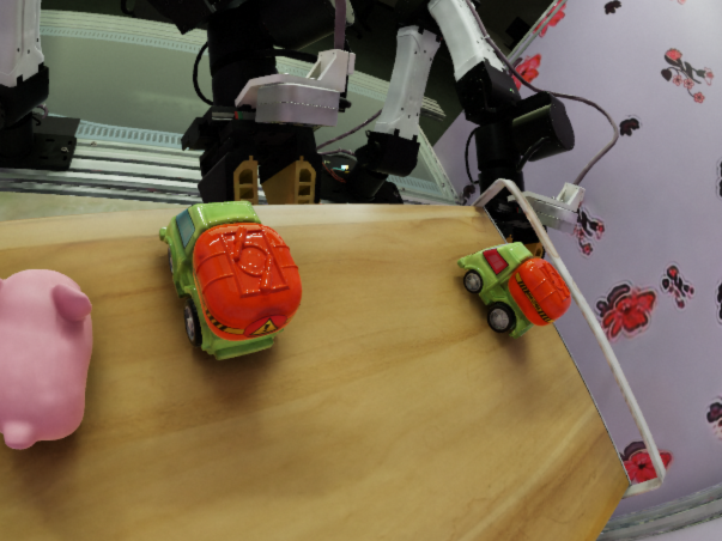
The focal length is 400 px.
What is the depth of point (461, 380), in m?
0.15
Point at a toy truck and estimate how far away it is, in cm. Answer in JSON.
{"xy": [249, 290], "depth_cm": 8.8}
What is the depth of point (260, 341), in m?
0.11
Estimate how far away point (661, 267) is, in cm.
52.5
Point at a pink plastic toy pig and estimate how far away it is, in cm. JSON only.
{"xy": [14, 370], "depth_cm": 5.8}
